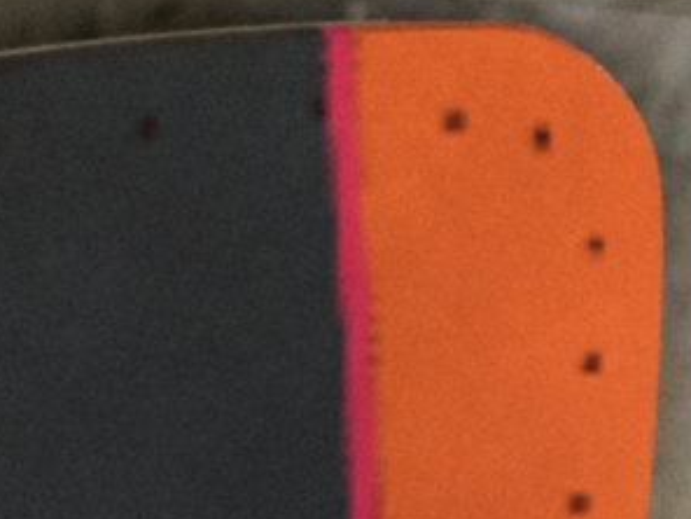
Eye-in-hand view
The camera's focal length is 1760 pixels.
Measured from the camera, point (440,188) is 15.2 centimeters away.
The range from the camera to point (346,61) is 14.9 centimeters.
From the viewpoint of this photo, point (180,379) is 15.6 centimeters away.
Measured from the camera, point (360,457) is 15.8 centimeters away.
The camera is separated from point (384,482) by 15.8 centimeters.
